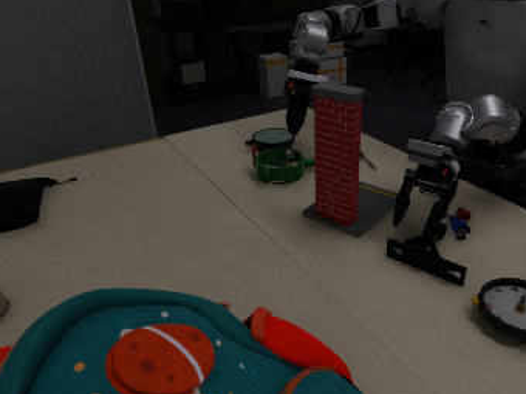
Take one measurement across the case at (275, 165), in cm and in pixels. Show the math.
Real span ~ 9.7 cm
Endpoints: (253, 164), (304, 168)
Span in the image = sqrt((304 - 253)**2 + (168 - 164)**2) = 51 px
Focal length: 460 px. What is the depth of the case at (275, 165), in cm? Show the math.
Depth = focal length * real span / span in the image = 460 * 9.7 / 51 = 87.5 cm
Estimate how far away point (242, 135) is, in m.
1.092
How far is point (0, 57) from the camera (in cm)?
101.4
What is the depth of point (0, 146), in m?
1.040
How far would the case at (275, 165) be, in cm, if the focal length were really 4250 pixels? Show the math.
Depth = focal length * real span / span in the image = 4250 * 9.7 / 51 = 808.3 cm
